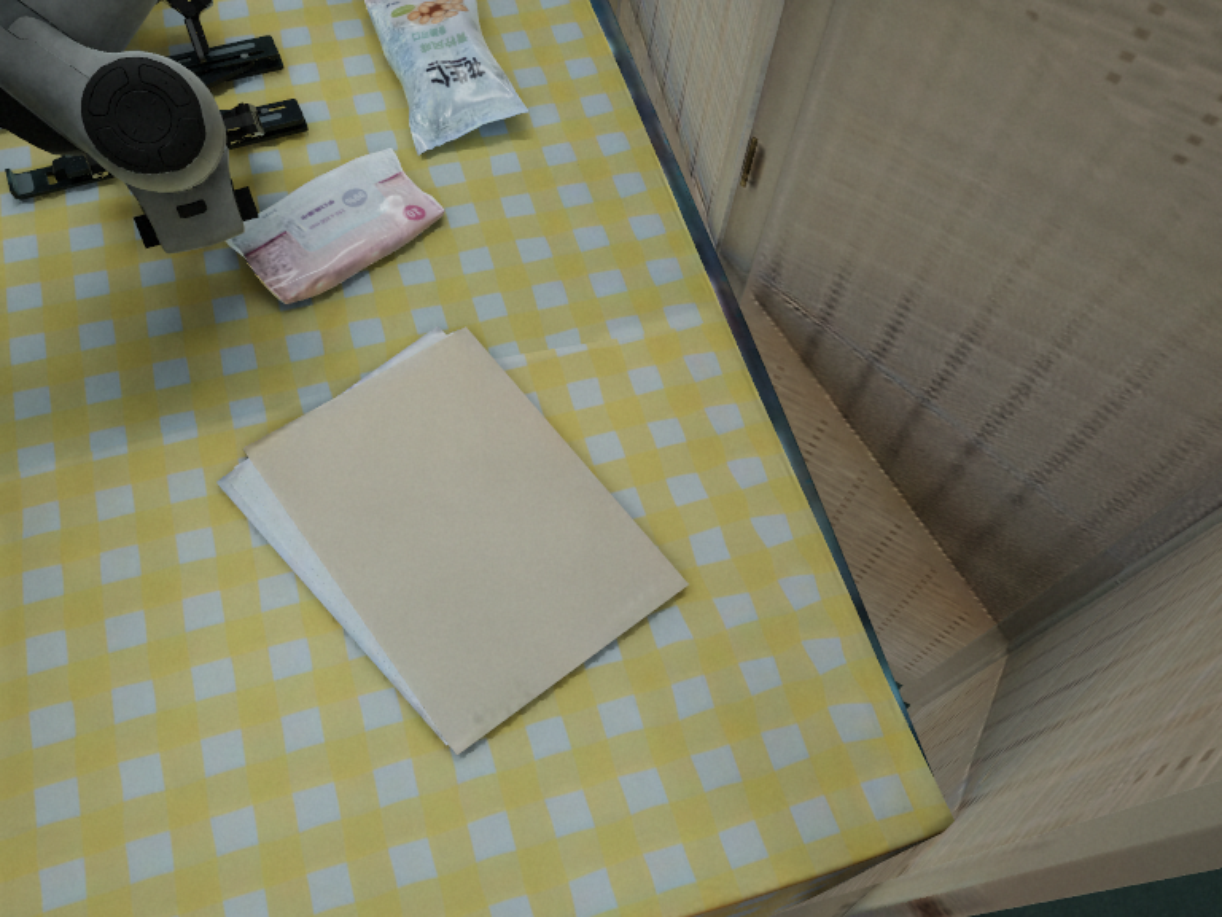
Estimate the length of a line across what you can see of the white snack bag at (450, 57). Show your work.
Actual span ≈ 9.3 cm
Endpoints: (397, 76), (486, 45)
Span in pixels = sqrt((486 - 397)^2 + (76 - 45)^2) = 94 px
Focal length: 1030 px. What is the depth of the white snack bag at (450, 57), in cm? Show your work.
Depth = focal length * actual span / span in pixels = 1030 * 9.3 / 94 = 101.9 cm
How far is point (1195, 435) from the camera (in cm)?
84.9
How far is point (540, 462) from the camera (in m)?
0.84
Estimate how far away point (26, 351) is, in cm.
85.9
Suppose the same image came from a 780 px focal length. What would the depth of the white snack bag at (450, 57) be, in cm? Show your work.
Depth = focal length * actual span / span in pixels = 780 * 9.3 / 94 = 77.2 cm
